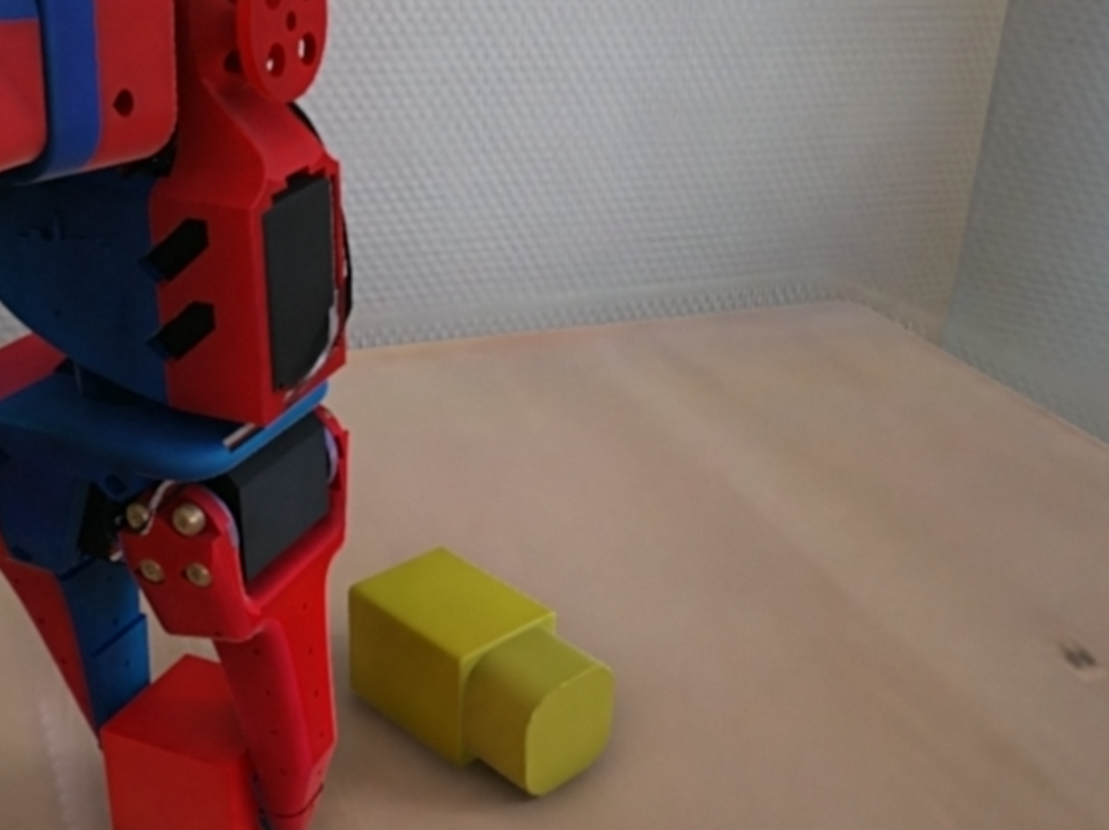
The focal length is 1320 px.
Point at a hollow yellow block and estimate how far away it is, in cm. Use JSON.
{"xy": [493, 703], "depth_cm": 28.9}
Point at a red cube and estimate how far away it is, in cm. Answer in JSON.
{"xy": [171, 805], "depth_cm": 26.7}
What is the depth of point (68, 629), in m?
0.266
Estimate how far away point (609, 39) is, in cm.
58.4
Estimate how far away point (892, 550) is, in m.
0.404
